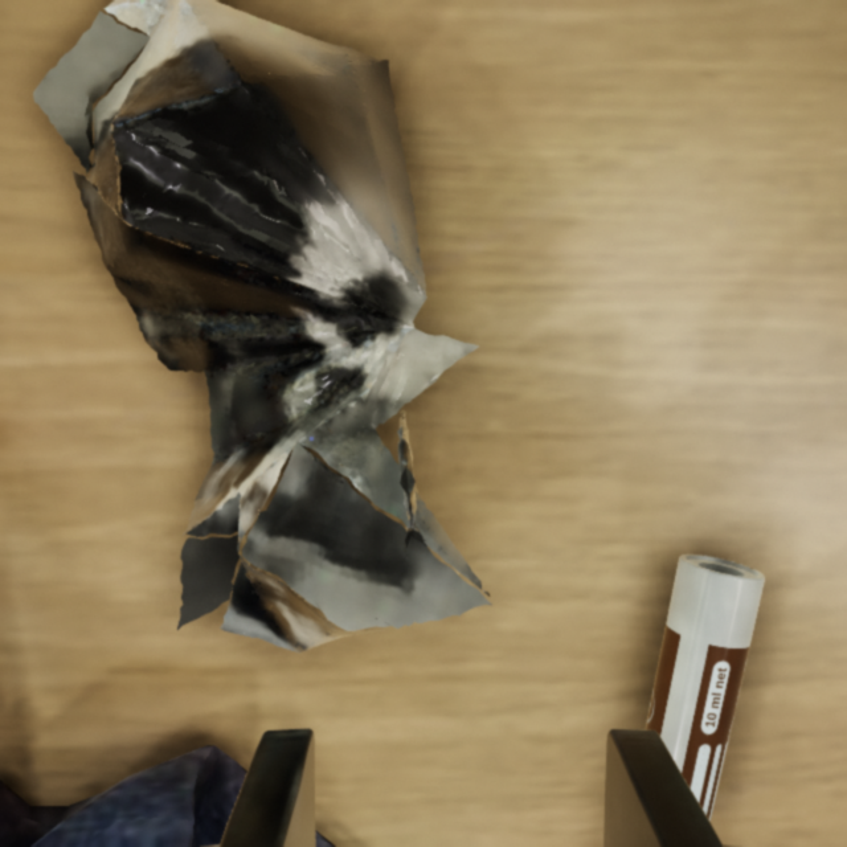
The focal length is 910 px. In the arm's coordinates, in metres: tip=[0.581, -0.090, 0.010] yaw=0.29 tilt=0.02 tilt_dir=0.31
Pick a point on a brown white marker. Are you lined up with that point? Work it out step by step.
Brown white marker: pixel (699, 692)
Spot straight below the gripper: (440, 627)
Gap right in the picture ≈ 0.054 m
Gap up in the picture ≈ -0.009 m
Picture right, in the arm's axes = (cos(yaw), sin(yaw)) = (cos(0.29), sin(0.29)) = (0.958, 0.286)
Picture up, in the arm's axes = (-sin(yaw), cos(yaw)) = (-0.286, 0.958)
Move = gap right × picture right + gap up × picture up = 0.054 × (0.958, 0.286) + (-0.009) × (-0.286, 0.958) = (0.054, 0.007) m
New position = tip + move = (0.581, -0.090) + (0.054, 0.007) = (0.635, -0.083) m
Distance to move = √(0.054² + 0.007²) = 0.054 m
Lined up (within 0.02 m)? 0.054 ≥ 0.02, so no
